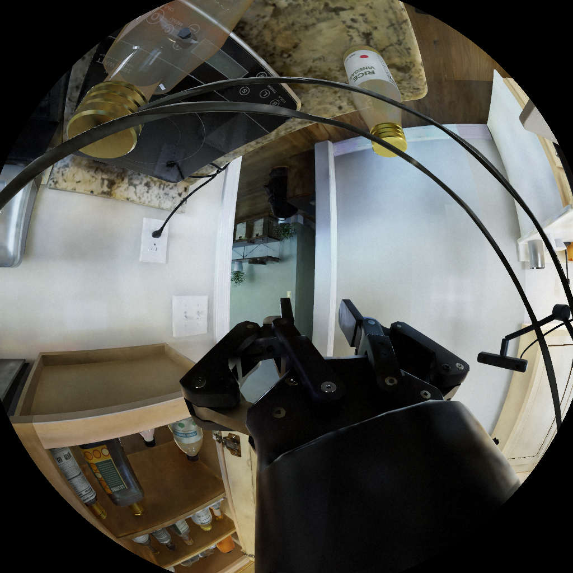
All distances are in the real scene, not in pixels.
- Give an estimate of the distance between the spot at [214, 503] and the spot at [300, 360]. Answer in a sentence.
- It comes to 56.6 cm.
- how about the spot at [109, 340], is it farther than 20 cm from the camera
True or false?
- true
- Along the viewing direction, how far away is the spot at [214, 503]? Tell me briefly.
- Estimated at 29.4 cm.
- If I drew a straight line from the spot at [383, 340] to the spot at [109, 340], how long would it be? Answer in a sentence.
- I'd say 58.7 cm.
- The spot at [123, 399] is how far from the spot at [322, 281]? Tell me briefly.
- Best guess: 131.6 cm.
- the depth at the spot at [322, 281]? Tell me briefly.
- Maybe 143.3 cm.
